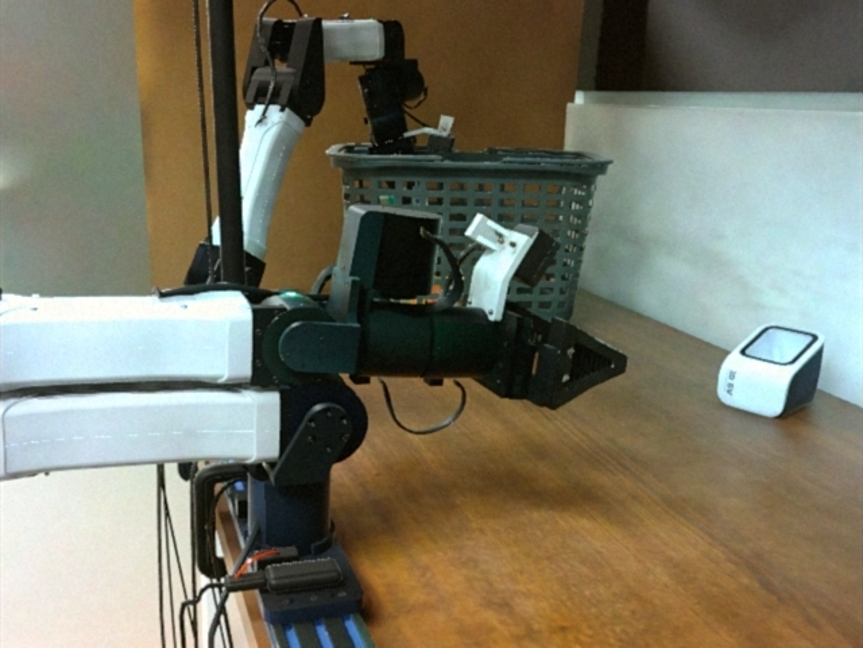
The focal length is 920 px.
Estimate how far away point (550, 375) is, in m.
0.677
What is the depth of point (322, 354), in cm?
64.6
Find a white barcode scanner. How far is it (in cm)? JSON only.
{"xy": [770, 363], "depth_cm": 112.1}
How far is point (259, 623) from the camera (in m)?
0.652
